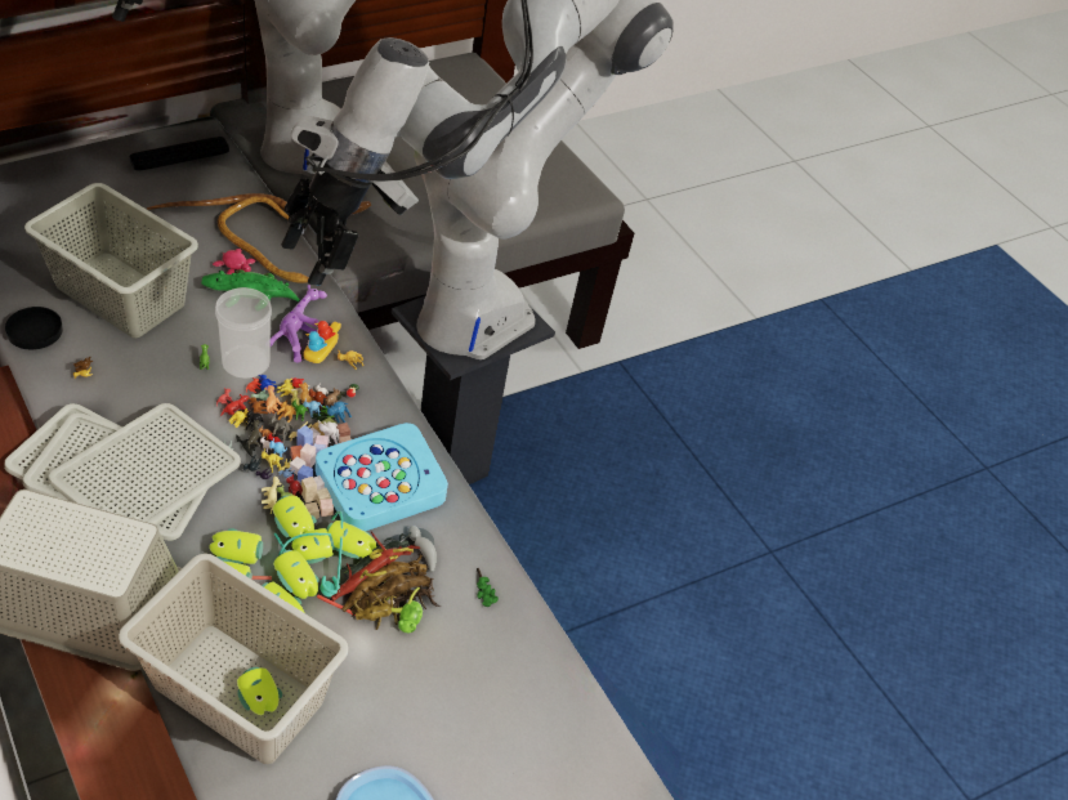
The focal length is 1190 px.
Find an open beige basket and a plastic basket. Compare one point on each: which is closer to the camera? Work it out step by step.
Open beige basket: at (204, 598), depth ≈ 171.7 cm
Plastic basket: at (86, 282), depth ≈ 209.0 cm
Comparison: 171.7 < 209.0
Answer: open beige basket
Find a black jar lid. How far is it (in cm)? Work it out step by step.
Pixel: (41, 335)
Edges: (5, 328), (62, 328)
Size in the image = 62 - 5 = 57 px
Real size ≈ 10.5 cm
Distance from the camera = focal length × real size / size in the image = 1190 × 10.5 / 57 = 219.2 cm
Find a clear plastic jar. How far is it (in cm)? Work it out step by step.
Pixel: (246, 358)
Edges: (243, 287), (243, 378)
Size in the image = 378 - 287 = 91 px
Real size ≈ 15.8 cm
Distance from the camera = focal length × real size / size in the image = 1190 × 15.8 / 91 = 206.6 cm
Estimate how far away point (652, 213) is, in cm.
316.6
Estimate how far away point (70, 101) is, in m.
2.44
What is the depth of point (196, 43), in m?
2.46
